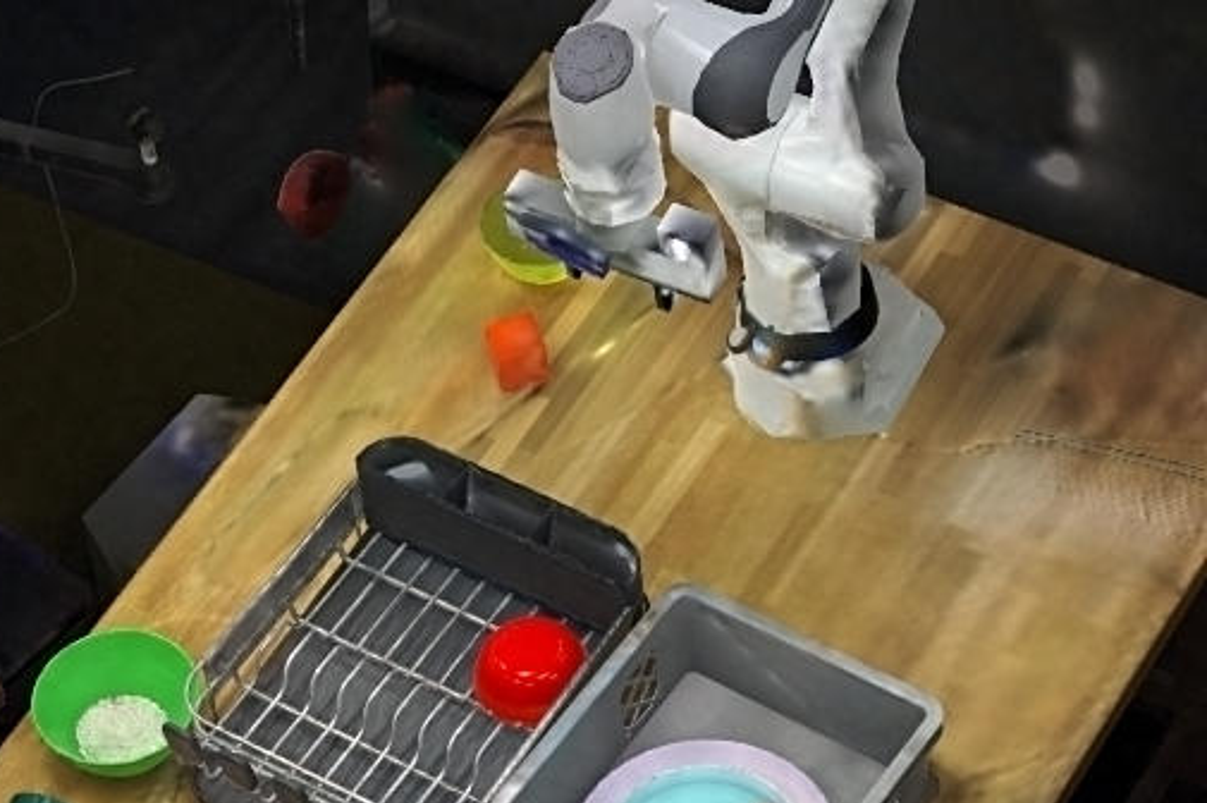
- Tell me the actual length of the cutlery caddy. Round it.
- 1 foot
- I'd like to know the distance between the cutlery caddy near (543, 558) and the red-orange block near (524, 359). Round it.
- 1 foot
